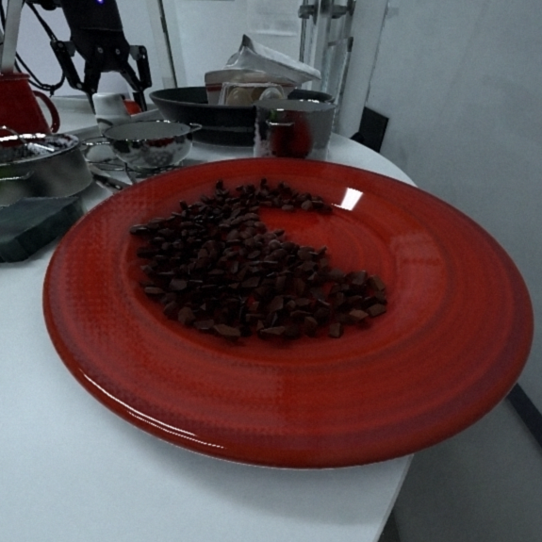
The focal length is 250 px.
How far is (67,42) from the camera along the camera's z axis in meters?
0.35

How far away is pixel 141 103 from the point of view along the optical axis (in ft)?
1.49

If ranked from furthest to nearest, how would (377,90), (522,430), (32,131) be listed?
1. (377,90)
2. (32,131)
3. (522,430)

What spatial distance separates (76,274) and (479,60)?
1.655ft

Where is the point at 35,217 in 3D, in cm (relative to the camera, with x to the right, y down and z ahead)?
(-16.6, -3.8, 17.2)

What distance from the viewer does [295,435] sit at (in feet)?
0.23

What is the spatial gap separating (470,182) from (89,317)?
0.44 metres

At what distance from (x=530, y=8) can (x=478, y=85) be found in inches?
2.88

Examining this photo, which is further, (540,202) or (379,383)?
(540,202)

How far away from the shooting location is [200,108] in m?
0.31

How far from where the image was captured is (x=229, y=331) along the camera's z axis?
10.5 cm

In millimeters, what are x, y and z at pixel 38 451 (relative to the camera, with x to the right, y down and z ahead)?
(-79, 61, 86)

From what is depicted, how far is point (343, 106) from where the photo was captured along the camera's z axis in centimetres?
98.1

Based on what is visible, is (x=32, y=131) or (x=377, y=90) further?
(x=377, y=90)

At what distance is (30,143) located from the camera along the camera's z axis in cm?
20.9

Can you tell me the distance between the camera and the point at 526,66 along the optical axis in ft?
0.85

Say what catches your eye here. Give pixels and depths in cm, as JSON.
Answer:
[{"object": "steel cup", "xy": [303, 139], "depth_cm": 25.0}]

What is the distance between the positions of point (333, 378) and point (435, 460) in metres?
0.48
